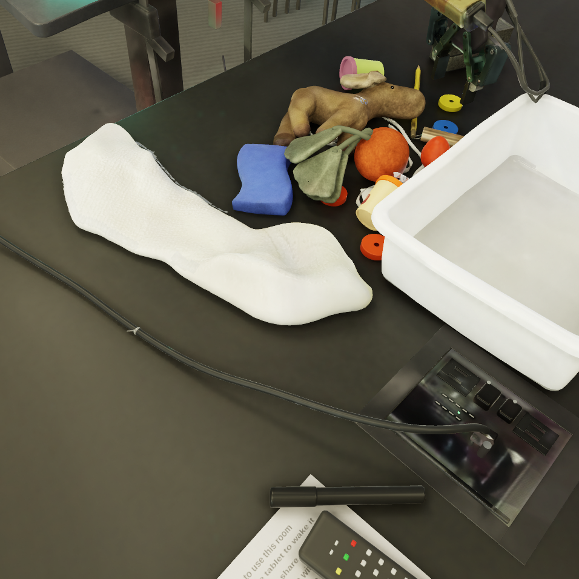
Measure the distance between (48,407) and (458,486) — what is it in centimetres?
38.5

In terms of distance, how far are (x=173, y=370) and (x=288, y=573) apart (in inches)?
8.68

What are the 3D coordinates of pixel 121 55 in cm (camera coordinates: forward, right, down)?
(231.2, -62.2, -86.6)

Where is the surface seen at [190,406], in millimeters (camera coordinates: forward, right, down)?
(599, -95, 112)

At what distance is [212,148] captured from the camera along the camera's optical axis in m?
0.848

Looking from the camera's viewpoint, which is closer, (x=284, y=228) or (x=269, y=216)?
(x=284, y=228)

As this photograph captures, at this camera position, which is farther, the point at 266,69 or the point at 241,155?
the point at 266,69

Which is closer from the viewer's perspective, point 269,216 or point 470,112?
point 269,216

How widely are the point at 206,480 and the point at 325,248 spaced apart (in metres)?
0.272

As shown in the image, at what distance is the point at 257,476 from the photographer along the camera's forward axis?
55.9 cm

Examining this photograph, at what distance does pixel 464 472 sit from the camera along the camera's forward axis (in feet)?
1.880

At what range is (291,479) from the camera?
1.834 feet

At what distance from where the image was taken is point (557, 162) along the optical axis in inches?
32.62

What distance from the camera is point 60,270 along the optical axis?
696 millimetres

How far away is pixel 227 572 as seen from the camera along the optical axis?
0.504 meters

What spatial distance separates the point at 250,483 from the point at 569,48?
37.64 inches

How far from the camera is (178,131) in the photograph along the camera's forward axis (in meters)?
0.867

